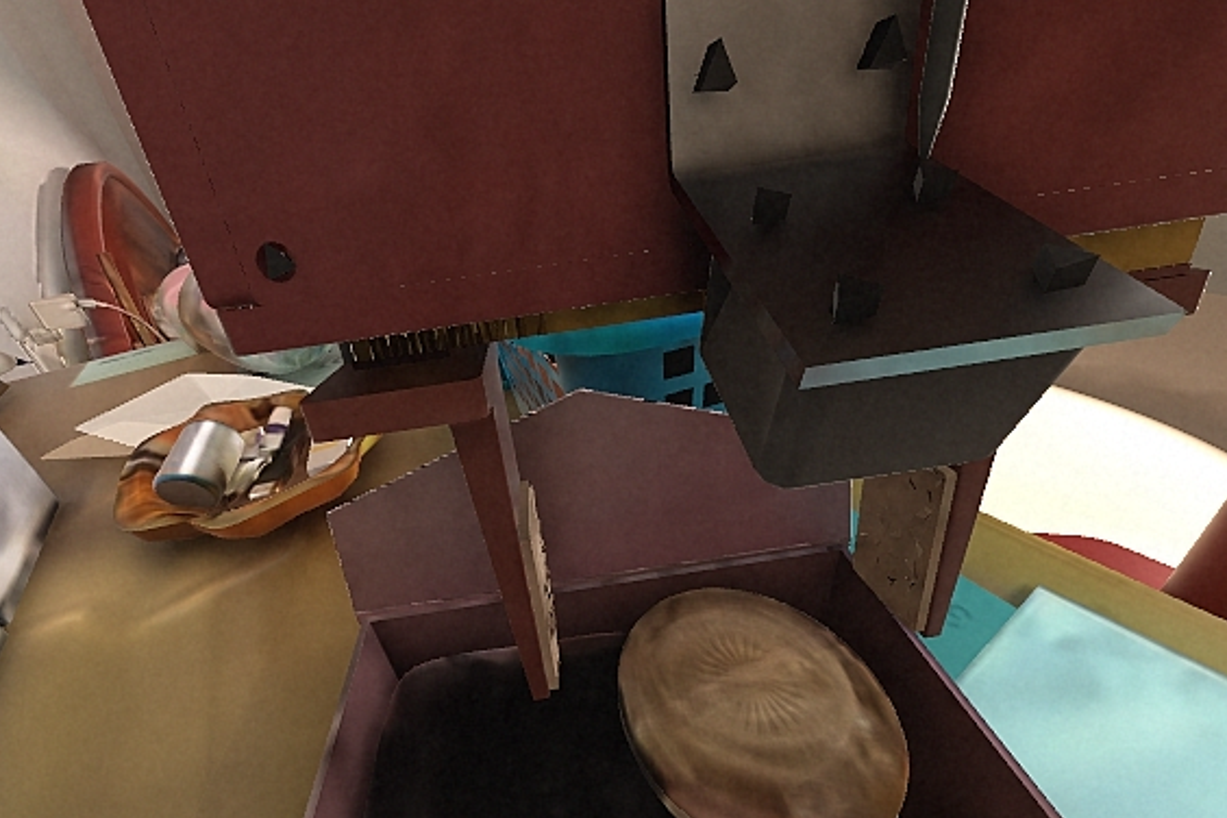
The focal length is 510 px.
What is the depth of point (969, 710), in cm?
10.6
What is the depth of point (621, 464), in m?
0.139
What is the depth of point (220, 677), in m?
0.205
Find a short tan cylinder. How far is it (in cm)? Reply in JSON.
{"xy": [725, 749], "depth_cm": 11.0}
